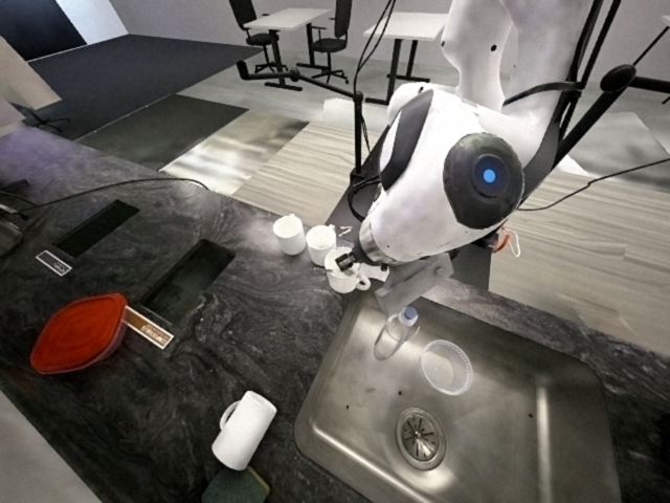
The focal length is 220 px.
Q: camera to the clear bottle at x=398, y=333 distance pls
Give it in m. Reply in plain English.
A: That's 0.41 meters.
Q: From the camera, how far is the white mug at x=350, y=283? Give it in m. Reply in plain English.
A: About 0.47 meters from the camera.
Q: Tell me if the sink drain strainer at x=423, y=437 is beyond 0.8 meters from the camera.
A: no
